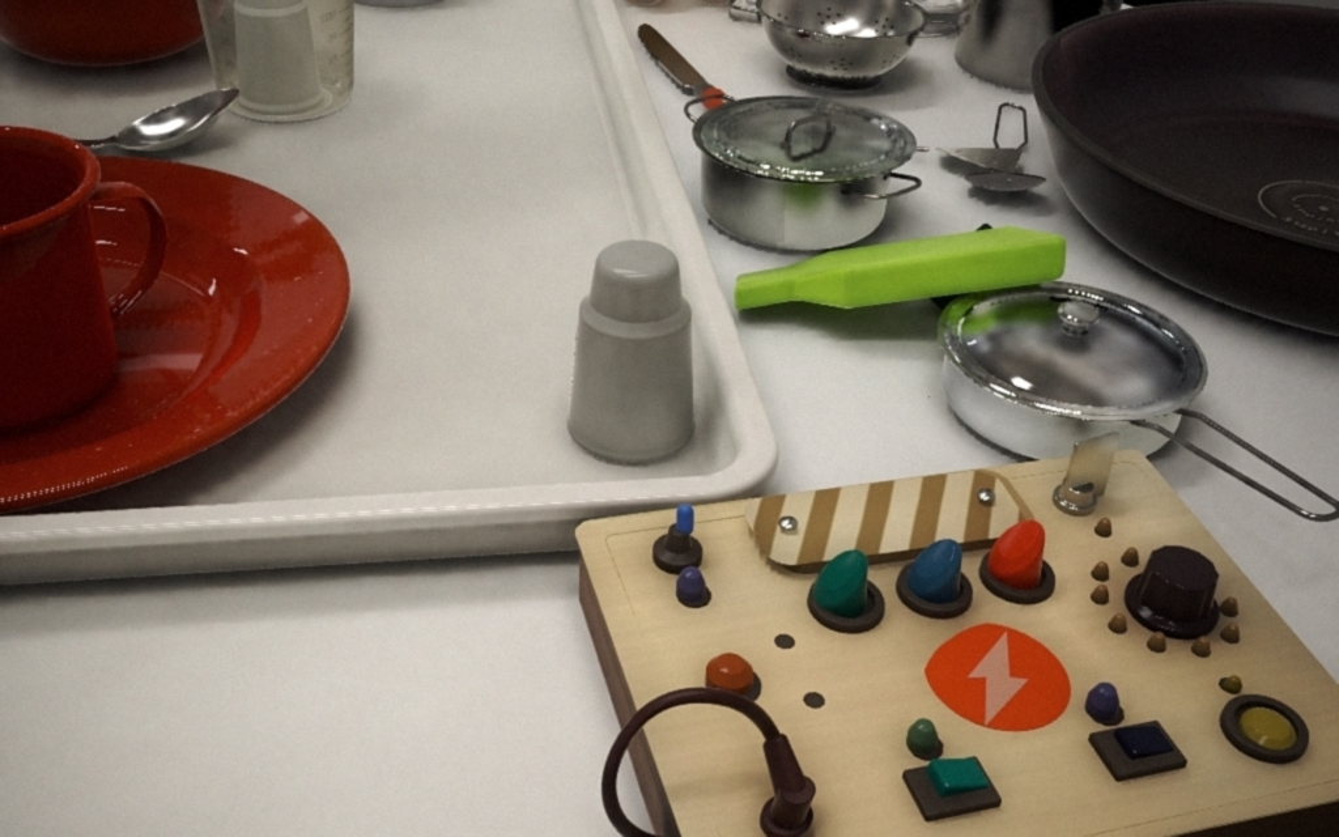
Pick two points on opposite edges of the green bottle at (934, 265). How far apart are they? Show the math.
True size ≈ 13.2 cm
Opposite edges: (735, 292), (1065, 249)
Size in the image = √((1065 - 735)² + (292 - 249)²) = 333 px
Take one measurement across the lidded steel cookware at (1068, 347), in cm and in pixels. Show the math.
True size ≈ 9.6 cm
Opposite edges: (944, 322), (1201, 374)
Size in the image = √((1201 - 944)² + (374 - 322)²) = 262 px
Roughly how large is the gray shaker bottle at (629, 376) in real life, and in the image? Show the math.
True size ≈ 4.2 cm
Opposite edges: (572, 374), (692, 379)
Size in the image = √((692 - 572)² + (379 - 374)²) = 120 px
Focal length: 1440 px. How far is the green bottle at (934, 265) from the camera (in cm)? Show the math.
Depth = focal length · true size / size in the image = 1440 · 13.2 / 333 = 57.1 cm
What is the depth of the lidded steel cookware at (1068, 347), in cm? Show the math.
Depth = focal length · true size / size in the image = 1440 · 9.6 / 262 = 52.8 cm
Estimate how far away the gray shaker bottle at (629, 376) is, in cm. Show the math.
Depth = focal length · true size / size in the image = 1440 · 4.2 / 120 = 50.4 cm
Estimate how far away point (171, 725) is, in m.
0.406
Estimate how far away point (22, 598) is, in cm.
44.6
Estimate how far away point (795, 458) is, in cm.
52.6
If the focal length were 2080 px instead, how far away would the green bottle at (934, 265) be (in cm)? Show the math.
Depth = focal length · true size / size in the image = 2080 · 13.2 / 333 = 82.5 cm
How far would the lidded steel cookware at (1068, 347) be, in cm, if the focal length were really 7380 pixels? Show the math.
Depth = focal length · true size / size in the image = 7380 · 9.6 / 262 = 270.4 cm
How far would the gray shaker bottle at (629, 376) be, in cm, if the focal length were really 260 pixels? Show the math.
Depth = focal length · true size / size in the image = 260 · 4.2 / 120 = 9.1 cm
